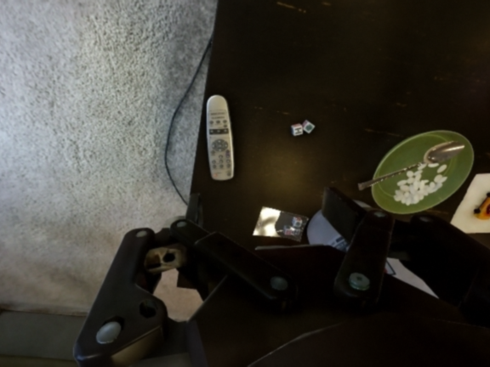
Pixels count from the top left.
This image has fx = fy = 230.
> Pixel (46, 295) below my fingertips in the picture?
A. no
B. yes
B. yes
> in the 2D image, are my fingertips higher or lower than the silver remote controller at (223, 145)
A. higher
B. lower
B. lower
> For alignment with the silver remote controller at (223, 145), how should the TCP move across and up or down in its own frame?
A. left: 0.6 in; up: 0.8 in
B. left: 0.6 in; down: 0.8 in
B. left: 0.6 in; down: 0.8 in
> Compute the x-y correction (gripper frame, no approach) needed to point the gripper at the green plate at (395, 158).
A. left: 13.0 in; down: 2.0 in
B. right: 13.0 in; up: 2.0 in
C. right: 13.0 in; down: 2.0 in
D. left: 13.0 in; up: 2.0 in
C. right: 13.0 in; down: 2.0 in
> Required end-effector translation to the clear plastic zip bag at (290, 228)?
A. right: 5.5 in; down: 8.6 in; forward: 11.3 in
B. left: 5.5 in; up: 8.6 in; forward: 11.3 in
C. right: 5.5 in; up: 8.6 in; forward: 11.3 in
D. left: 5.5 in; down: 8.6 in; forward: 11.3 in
A. right: 5.5 in; down: 8.6 in; forward: 11.3 in
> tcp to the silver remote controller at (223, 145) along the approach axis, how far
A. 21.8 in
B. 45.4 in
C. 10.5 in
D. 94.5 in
C. 10.5 in
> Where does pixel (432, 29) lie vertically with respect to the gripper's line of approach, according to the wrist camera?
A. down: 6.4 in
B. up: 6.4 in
B. up: 6.4 in
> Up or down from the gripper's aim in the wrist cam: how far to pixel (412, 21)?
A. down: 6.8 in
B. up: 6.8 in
B. up: 6.8 in
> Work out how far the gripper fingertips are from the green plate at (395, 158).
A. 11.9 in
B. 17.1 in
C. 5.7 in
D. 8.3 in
B. 17.1 in
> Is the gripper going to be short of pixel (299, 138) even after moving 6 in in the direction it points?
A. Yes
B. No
A. Yes
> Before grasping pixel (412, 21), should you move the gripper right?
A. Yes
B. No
A. Yes
